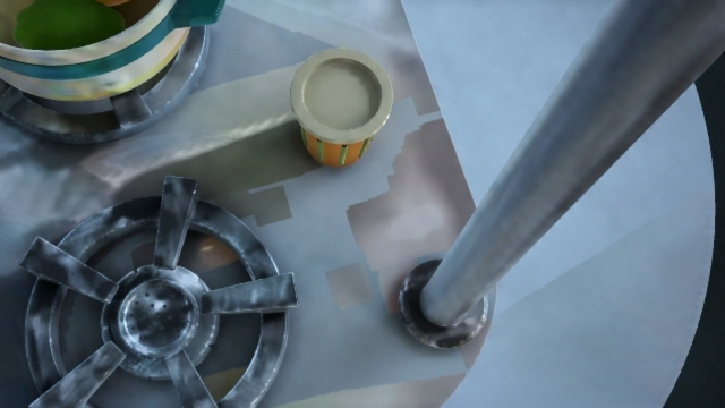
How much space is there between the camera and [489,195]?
28.8cm

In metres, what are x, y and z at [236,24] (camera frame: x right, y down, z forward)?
(-0.073, -0.104, 0.492)

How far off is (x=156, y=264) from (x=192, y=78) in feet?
0.364

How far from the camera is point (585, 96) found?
0.199 meters

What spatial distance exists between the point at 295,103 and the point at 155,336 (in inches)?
5.25

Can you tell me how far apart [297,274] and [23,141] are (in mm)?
166

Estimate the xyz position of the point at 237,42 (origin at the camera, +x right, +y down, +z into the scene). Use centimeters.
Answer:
(-7.2, -9.3, 48.8)

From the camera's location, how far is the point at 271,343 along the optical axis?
1.387 ft

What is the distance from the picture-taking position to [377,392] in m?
0.431

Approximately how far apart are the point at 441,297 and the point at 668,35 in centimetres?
24.5

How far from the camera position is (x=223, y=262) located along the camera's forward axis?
17.58 inches

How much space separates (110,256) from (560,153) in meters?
0.288

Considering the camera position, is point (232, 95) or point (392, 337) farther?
point (232, 95)

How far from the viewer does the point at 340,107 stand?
42.3 cm

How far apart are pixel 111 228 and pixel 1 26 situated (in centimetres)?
12.3

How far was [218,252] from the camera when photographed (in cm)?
44.8

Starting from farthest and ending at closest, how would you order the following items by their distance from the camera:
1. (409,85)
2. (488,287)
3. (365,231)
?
(409,85) > (365,231) > (488,287)

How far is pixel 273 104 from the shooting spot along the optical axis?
1.566 ft

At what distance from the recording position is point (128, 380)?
1.391 feet

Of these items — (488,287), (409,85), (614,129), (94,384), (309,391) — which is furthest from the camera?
(409,85)

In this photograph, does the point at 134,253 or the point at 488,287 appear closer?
the point at 488,287

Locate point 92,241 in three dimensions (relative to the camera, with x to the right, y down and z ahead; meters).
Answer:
(-0.138, 0.019, 0.433)

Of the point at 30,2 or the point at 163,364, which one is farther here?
the point at 30,2
